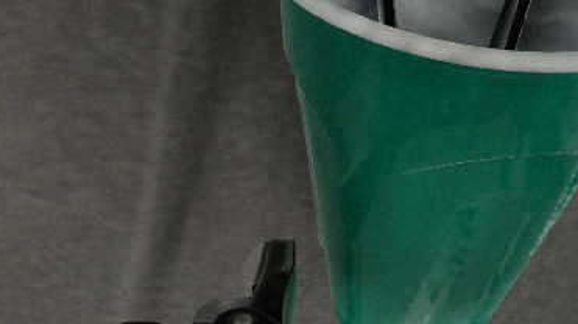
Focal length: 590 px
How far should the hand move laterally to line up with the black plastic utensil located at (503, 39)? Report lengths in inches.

Should be 0.7 in right.

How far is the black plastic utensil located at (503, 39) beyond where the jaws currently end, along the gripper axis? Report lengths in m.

Something like 0.022 m.

